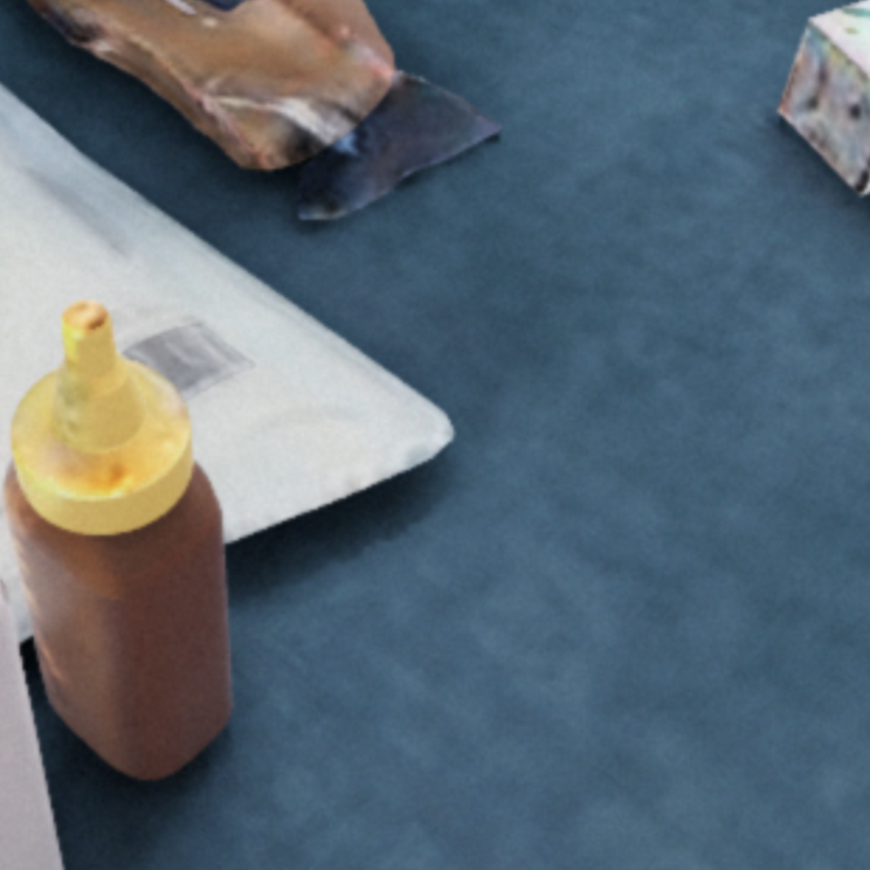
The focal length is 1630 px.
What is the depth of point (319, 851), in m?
0.432
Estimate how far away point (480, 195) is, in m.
0.596
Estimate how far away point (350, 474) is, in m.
0.484
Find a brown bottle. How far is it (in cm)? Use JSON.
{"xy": [102, 651], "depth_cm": 38.8}
